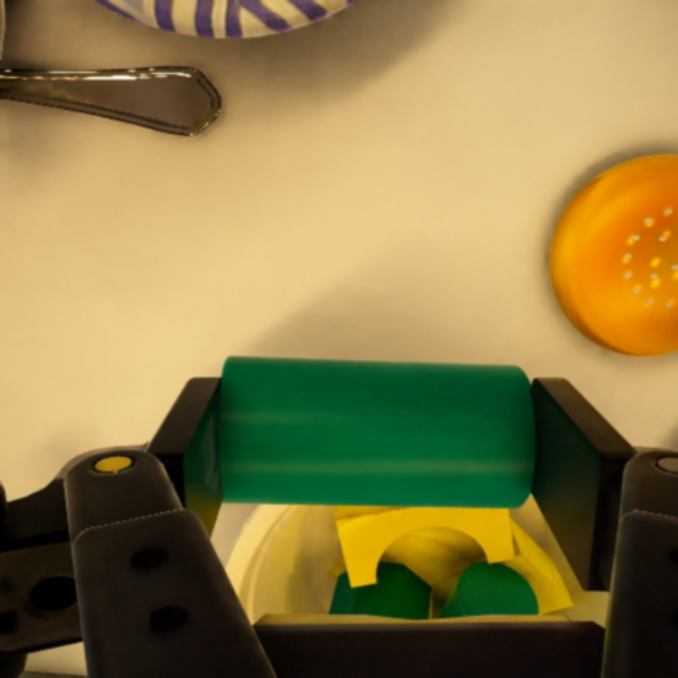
Measured in 3D, the distance from the silver utensil @ 137,99 to the green cylinder @ 264,442 is 0.16 m.
The z-distance from the camera to the silver utensil @ 137,99 is 0.24 m.
The green cylinder @ 264,442 appears at a camera distance of 0.13 m.
The z-distance from the camera to point 133,240 is 0.25 m.
The camera sees point 176,240 at a depth of 0.25 m.
